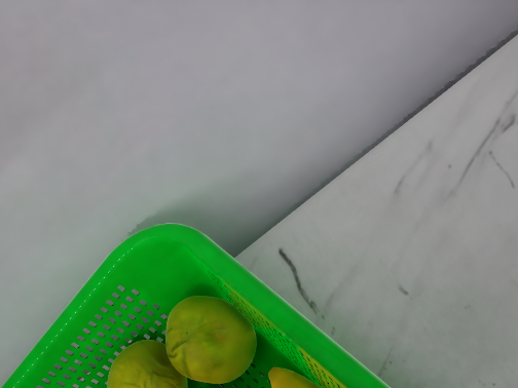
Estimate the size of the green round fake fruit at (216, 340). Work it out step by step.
Actual span ≈ 7.0 cm
Edge pixels: (165, 333), (256, 346)
Span in the image = √((256 - 165)² + (346 - 333)²) = 92 px
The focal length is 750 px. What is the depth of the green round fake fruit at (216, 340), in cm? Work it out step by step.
Distance = focal length × actual span / span in the image = 750 × 7.0 / 92 = 57.1 cm
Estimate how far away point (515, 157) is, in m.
0.55
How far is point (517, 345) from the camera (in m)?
0.49
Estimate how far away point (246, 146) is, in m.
0.60
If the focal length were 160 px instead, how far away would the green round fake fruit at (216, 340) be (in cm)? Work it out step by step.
Distance = focal length × actual span / span in the image = 160 × 7.0 / 92 = 12.2 cm
